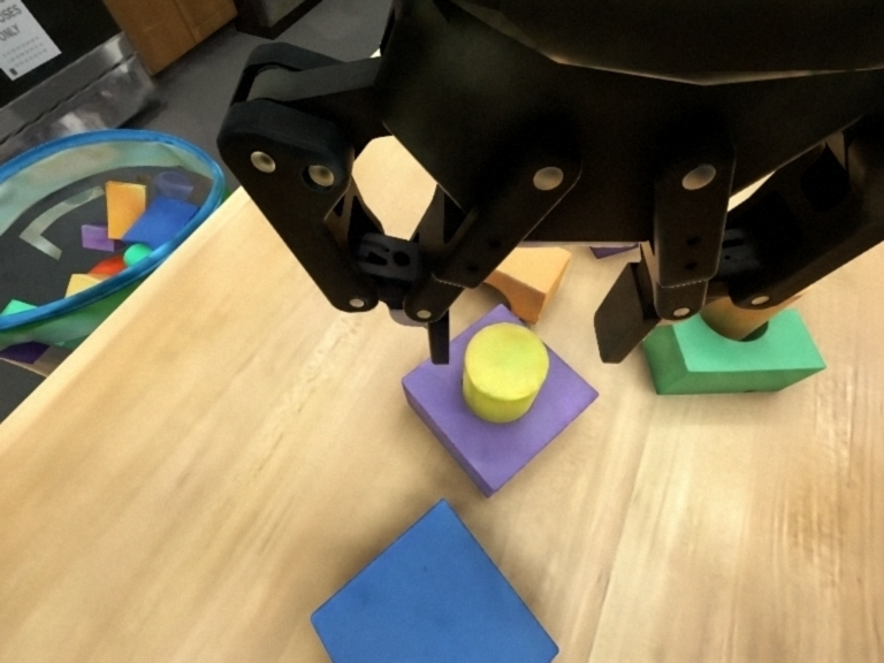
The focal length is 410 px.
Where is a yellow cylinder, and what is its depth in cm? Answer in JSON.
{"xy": [503, 388], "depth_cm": 17.7}
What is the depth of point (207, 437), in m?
0.246
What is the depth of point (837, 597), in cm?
20.1
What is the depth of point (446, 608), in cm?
17.1
